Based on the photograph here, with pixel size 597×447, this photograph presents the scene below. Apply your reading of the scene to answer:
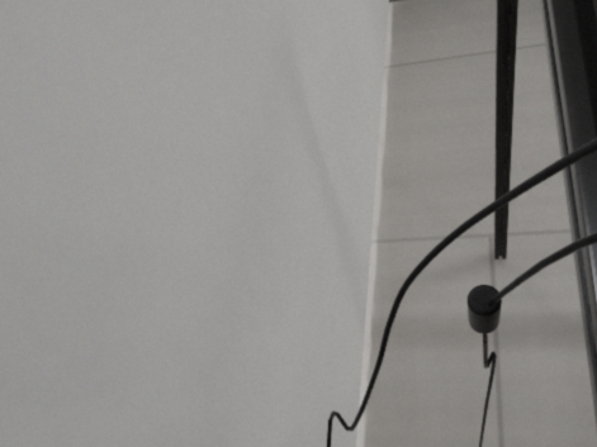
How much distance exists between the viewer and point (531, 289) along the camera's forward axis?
897 mm

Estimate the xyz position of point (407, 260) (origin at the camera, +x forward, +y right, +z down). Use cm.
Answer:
(100.8, 22.4, 7.3)

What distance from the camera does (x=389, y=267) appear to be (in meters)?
1.011

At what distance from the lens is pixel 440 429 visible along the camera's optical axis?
812mm

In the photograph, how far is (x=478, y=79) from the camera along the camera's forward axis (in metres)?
1.216

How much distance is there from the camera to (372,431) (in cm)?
84.6

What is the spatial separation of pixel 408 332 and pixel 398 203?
286 millimetres

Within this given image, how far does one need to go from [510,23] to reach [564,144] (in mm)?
473

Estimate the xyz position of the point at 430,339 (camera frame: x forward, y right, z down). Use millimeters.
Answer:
(903, 243, 205)

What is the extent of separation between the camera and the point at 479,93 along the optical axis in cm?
119.1

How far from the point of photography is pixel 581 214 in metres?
0.138

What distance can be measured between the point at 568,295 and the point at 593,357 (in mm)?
846

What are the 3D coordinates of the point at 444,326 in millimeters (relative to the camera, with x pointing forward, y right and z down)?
(910, 269, 182)

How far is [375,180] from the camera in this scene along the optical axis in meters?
1.143

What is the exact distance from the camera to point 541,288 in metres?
0.893
